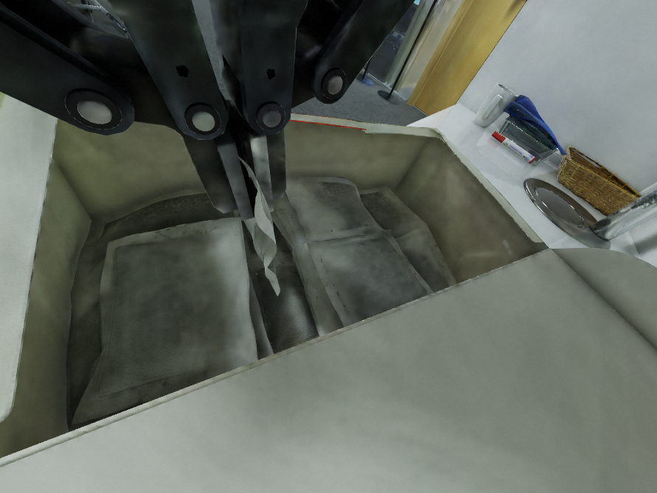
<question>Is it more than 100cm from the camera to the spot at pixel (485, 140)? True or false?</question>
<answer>False</answer>
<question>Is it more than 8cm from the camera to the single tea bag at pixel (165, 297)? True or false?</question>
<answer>True</answer>
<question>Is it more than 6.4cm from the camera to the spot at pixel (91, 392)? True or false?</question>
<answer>True</answer>
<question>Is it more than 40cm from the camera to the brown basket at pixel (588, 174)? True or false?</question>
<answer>True</answer>
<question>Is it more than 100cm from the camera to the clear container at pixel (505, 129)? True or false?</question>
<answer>False</answer>
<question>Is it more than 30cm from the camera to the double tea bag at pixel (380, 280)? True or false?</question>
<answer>False</answer>
